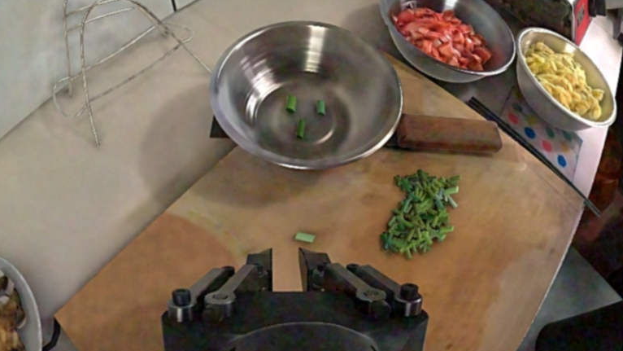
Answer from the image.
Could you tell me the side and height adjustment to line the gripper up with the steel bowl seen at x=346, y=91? Right by 6.7 cm, up by 11.8 cm
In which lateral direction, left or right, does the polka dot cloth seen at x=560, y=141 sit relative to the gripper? Right
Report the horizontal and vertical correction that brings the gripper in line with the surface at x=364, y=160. Right by 7.7 cm, up by 5.1 cm
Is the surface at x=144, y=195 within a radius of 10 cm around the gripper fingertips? Nope
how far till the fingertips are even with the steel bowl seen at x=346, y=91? 14.5 cm
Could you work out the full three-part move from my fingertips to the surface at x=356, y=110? Right by 7.4 cm, up by 9.9 cm, forward by 13.4 cm
